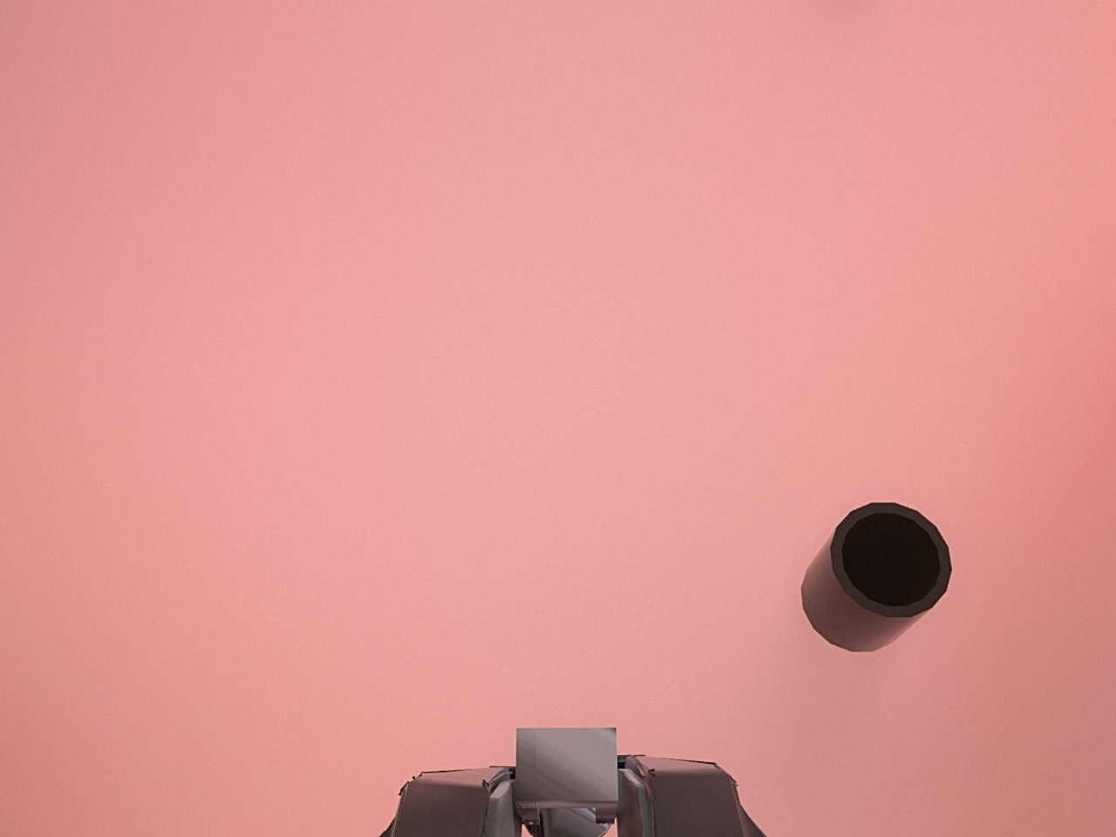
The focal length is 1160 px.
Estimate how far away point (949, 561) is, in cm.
14.0
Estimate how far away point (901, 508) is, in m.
0.143
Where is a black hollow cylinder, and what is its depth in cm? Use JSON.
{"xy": [842, 592], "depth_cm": 13.9}
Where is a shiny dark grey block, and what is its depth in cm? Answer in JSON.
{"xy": [558, 792], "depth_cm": 11.3}
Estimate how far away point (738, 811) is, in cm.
8.8
